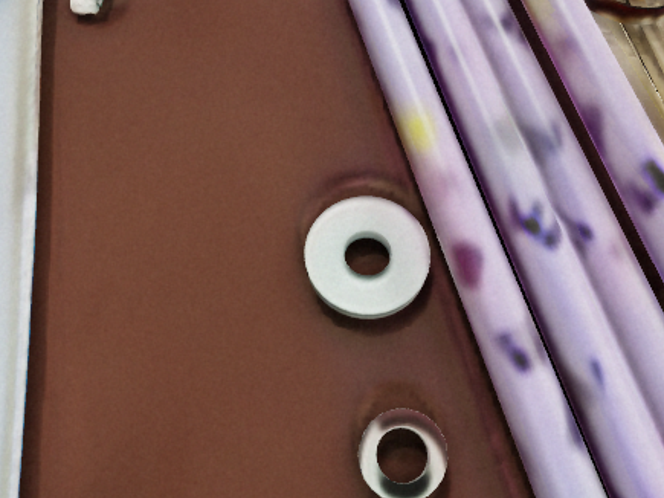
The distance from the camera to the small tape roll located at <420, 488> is 24.7 cm.
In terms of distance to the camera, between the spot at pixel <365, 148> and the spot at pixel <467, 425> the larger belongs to the spot at pixel <365, 148>.
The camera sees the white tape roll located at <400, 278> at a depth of 28.5 cm.
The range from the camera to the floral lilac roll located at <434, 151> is 29.6 cm.
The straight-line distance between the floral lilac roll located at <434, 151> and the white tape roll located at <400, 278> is 7.0 cm.
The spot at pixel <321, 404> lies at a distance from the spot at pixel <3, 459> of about 14.4 cm.
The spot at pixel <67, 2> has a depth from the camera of 37.4 cm.
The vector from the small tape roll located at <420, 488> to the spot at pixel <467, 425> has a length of 4.0 cm.
